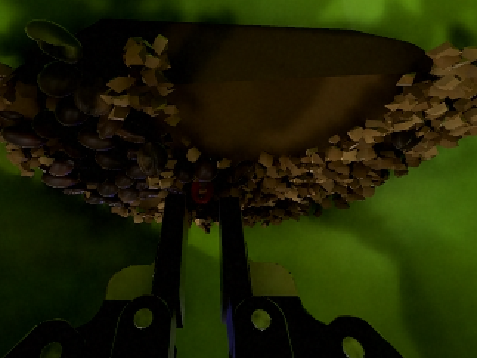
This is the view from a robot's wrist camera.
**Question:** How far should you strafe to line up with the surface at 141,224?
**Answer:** Left: 26 mm.

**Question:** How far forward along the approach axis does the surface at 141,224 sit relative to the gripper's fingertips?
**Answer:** 5 mm.

